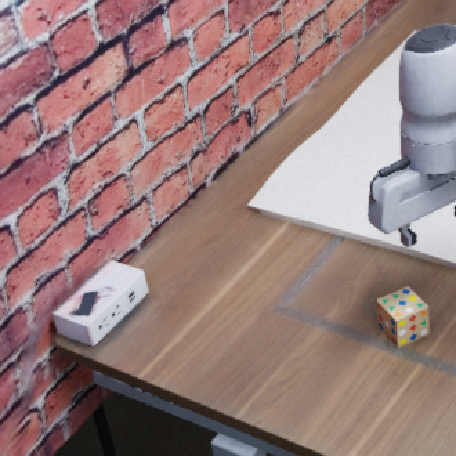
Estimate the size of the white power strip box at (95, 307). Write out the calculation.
Actual size ≈ 14.8 cm
Opposite edges: (66, 337), (135, 268)
Size in pixels = √((135 - 66)² + (337 - 268)²) = 98 px
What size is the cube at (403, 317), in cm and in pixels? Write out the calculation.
Actual size ≈ 7.5 cm
Opposite edges: (392, 293), (414, 341)
Size in pixels = √((414 - 392)² + (341 - 293)²) = 53 px
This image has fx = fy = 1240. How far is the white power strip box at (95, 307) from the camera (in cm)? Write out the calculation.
Distance = focal length × actual size / size in pixels = 1240 × 14.8 / 98 = 187.3 cm
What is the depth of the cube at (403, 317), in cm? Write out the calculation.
Distance = focal length × actual size / size in pixels = 1240 × 7.5 / 53 = 175.5 cm
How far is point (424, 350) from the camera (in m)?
1.768
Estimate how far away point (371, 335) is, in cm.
180.3
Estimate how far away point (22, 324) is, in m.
1.814
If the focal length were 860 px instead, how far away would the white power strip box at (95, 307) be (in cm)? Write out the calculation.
Distance = focal length × actual size / size in pixels = 860 × 14.8 / 98 = 129.9 cm
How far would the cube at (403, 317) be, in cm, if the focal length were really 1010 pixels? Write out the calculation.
Distance = focal length × actual size / size in pixels = 1010 × 7.5 / 53 = 142.9 cm
